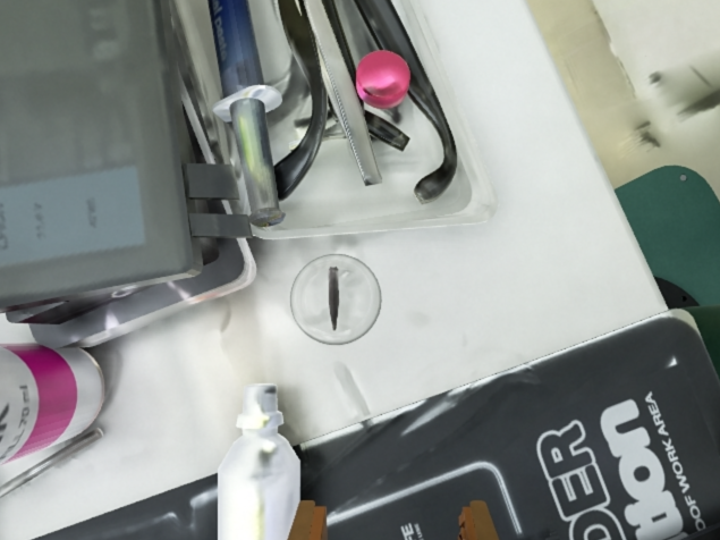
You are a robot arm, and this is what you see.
Compute the distance from the fingertips to the tweezers at (329, 60).

approximately 17.0cm

How far to go forward till I'm level with the pink bottle cap at (375, 81)?

approximately 10.9cm

In the tool frame, what's the up-or-down component of the offset to the pink bottle cap at (375, 81) from the tool axis?

up 11.8cm

Checking alignment with the thermal paste syringe at (239, 41): does the arm go left or right?

left

Within 2.1cm, is the end effector aimed at pixel (369, 492)?

no

What is pixel (37, 388)'s position relative to the fingertips, in the tool frame?

left 11.3cm, then up 2.3cm, then forward 3.1cm

Fingertips to pixel (140, 453), what's the distance?

approximately 11.9cm

